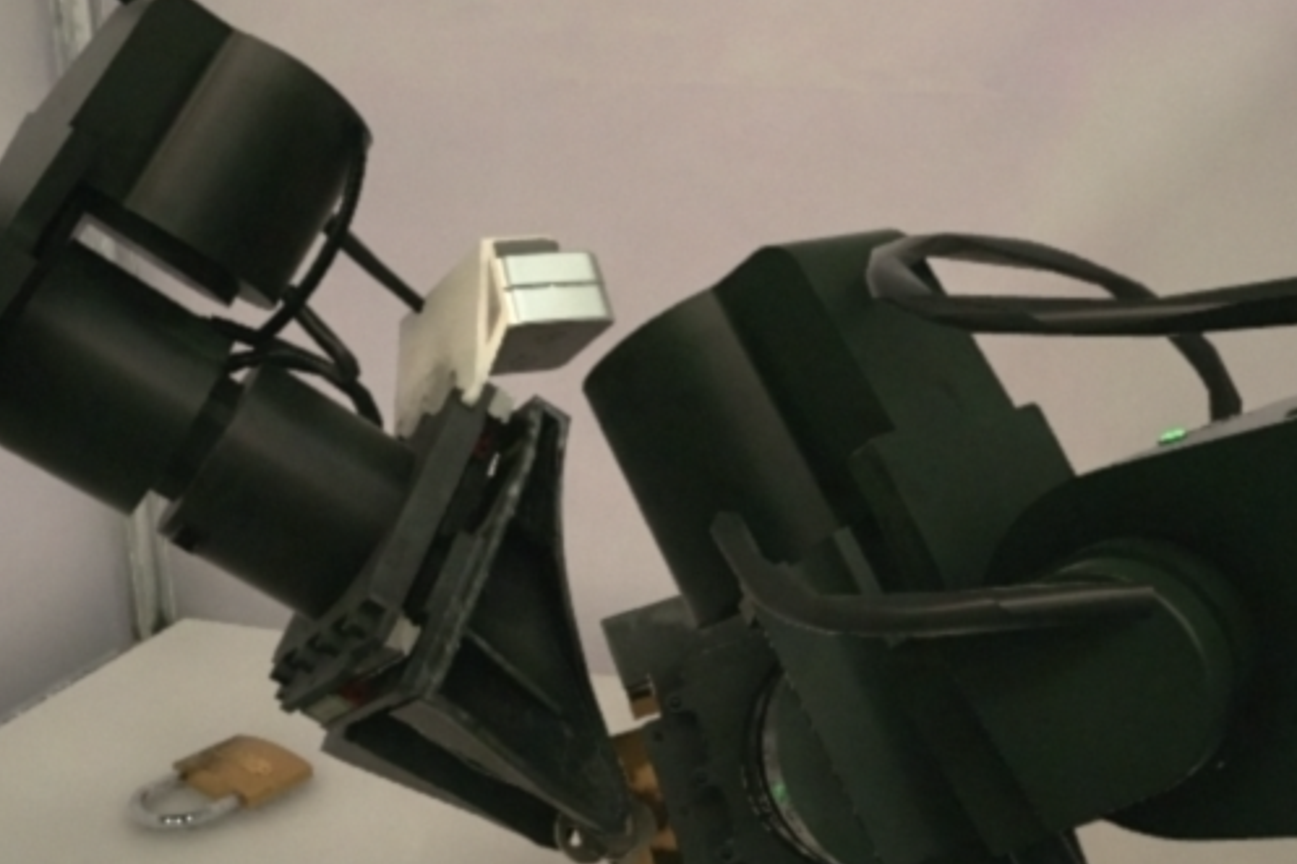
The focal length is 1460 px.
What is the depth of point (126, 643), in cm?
118.7
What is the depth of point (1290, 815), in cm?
19.9
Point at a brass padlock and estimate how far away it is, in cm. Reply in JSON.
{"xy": [249, 781], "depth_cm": 84.0}
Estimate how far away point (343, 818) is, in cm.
83.3
